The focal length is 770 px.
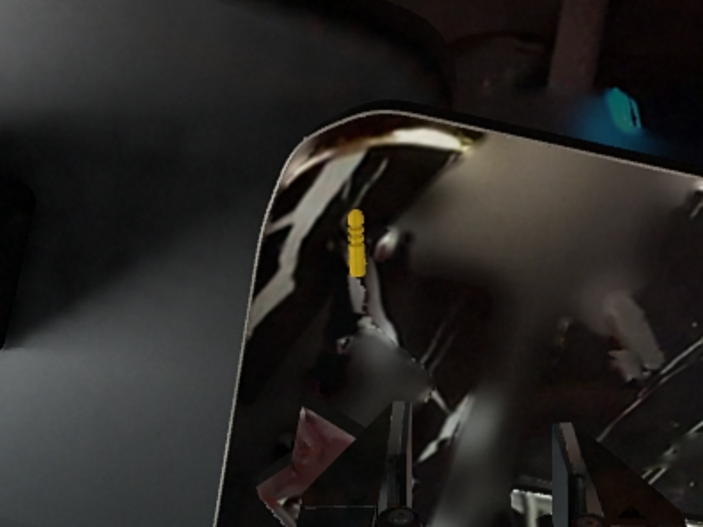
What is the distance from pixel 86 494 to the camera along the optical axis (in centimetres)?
74.8

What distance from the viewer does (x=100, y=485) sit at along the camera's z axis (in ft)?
2.435

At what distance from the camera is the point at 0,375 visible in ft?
2.311

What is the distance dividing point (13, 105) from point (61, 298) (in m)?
0.160

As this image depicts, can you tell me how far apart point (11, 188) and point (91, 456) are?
254 mm

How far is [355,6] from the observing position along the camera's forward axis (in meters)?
0.583

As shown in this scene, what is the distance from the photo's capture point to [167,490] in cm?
73.6

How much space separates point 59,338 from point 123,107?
8.29 inches

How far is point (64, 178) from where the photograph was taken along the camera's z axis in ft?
2.028

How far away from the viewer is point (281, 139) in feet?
1.905

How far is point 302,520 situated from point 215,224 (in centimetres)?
48.9

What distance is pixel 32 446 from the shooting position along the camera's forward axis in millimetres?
733

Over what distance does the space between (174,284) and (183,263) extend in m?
0.021

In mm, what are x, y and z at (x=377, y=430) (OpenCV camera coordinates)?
(6, 36, 177)

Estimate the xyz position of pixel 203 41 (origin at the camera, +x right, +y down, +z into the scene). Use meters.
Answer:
(-0.105, -0.161, 0.557)

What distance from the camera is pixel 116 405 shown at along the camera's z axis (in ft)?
2.307

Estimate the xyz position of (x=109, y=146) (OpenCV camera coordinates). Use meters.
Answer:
(-0.180, -0.091, 0.602)

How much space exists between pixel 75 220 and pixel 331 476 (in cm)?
52.4
